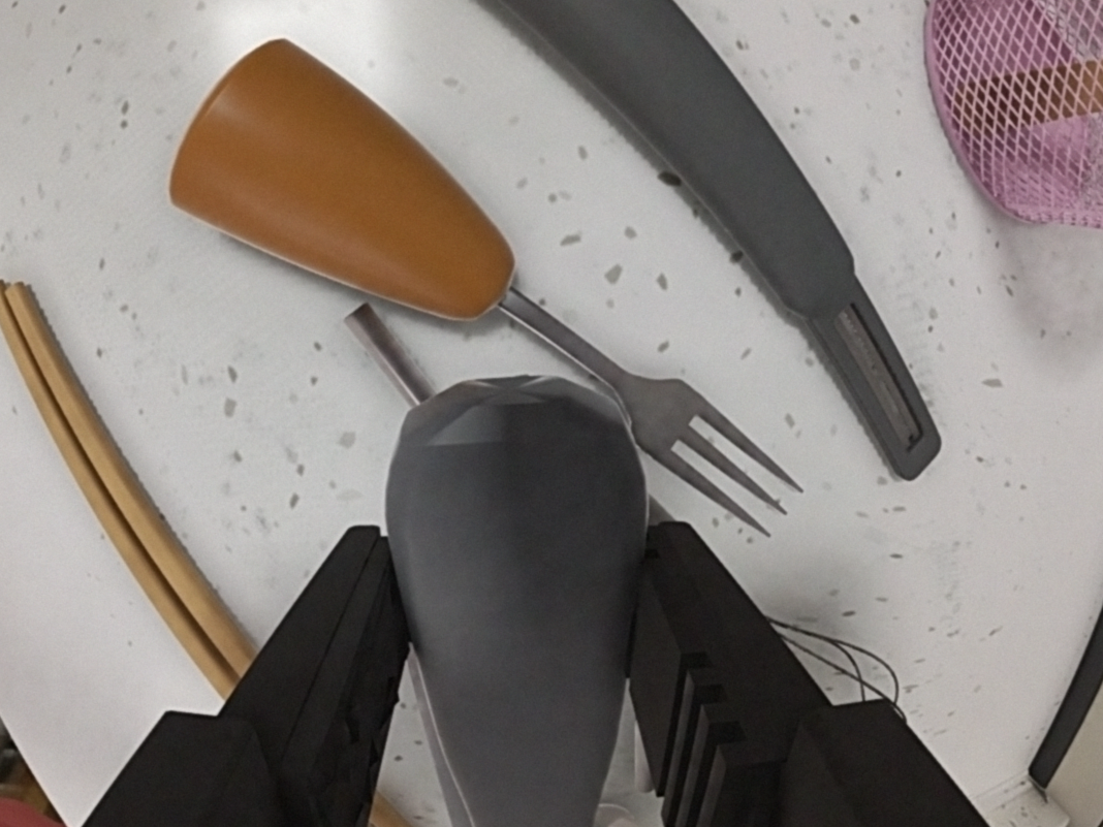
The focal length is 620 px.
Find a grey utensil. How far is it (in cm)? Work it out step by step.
Location: (505, 617)
Endpoints: (409, 632), (629, 632)
Span in the image = 629 - 409 = 220 px
True span: about 2.3 cm
Distance from the camera = focal length * true span / span in the image = 620 * 2.3 / 220 = 6.5 cm
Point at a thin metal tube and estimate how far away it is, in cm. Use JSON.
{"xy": [404, 373], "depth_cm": 11.1}
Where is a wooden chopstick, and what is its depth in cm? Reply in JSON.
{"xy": [164, 542], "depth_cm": 12.1}
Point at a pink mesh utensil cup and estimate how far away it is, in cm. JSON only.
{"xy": [1015, 164], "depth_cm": 9.9}
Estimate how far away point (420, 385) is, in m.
0.11
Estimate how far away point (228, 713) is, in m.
0.04
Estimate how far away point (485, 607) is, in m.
0.06
